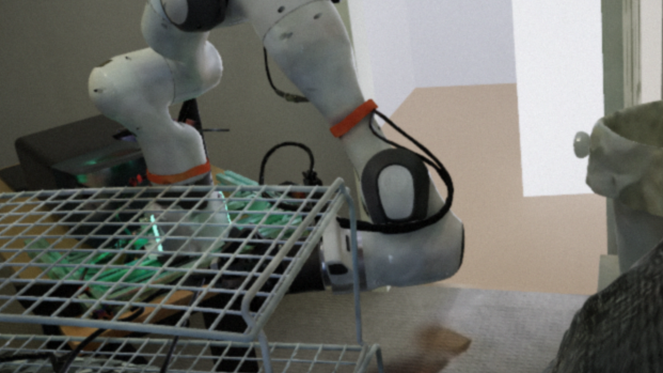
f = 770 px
### hey which is further back, the surface at (298,221) or the surface at (371,141)
the surface at (298,221)

### Does the camera see the surface at (108,0) from a shorter distance than the surface at (133,80)?
no

### Distance of the surface at (90,2) from the lens?
approx. 2.68 m

### Find the distance between the surface at (549,320) and the camera.
approx. 2.42 m

### Estimate how far from the lens the surface at (366,103) is.
approx. 1.11 m

### Tell me the distance between the surface at (371,141) and the surface at (90,2).
approx. 1.89 m

